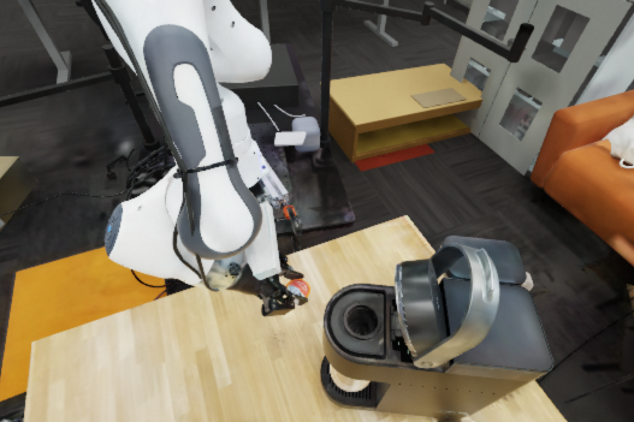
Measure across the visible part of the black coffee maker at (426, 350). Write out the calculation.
Physical span ≈ 26.6 cm
Edge pixels: (361, 379), (533, 303)
Apparent span = √((533 − 361)² + (379 − 303)²) = 188 px
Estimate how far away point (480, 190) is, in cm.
216.6
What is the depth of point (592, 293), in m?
1.71
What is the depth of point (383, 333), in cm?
46.5
